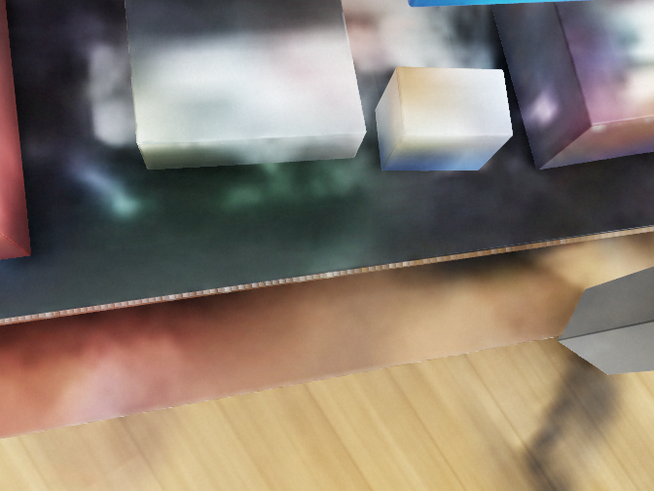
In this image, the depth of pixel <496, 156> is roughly 40.8 cm.
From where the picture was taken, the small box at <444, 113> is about 35.3 cm away.
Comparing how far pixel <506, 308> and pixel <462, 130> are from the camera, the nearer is pixel <462, 130>.
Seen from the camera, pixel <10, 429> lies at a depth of 41.6 cm.
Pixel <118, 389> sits 43.0 cm from the camera.
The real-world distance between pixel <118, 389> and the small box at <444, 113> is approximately 27.9 cm.
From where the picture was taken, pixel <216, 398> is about 43.6 cm away.
